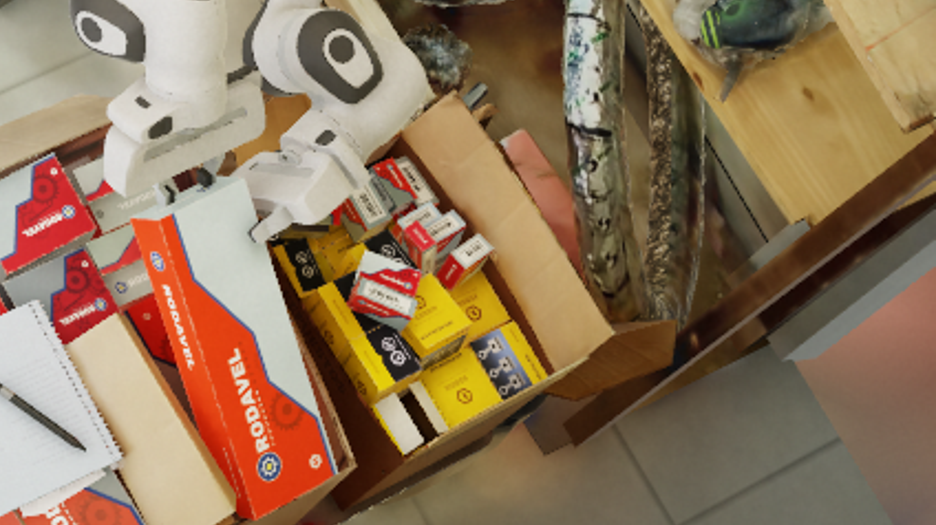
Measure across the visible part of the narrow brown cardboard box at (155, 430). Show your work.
Physical span ~ 8.5 cm
Opposite edges: (120, 452), (185, 412)
Span in pixels = sqrt((185 - 120)**2 + (452 - 412)**2) = 76 px
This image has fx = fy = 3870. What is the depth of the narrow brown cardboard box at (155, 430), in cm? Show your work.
Depth = focal length * physical span / span in pixels = 3870 * 8.5 / 76 = 432.8 cm
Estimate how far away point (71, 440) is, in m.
4.30
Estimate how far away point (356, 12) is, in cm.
549.3
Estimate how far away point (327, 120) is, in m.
4.36
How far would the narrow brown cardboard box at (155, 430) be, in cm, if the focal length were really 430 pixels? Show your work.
Depth = focal length * physical span / span in pixels = 430 * 8.5 / 76 = 48.1 cm
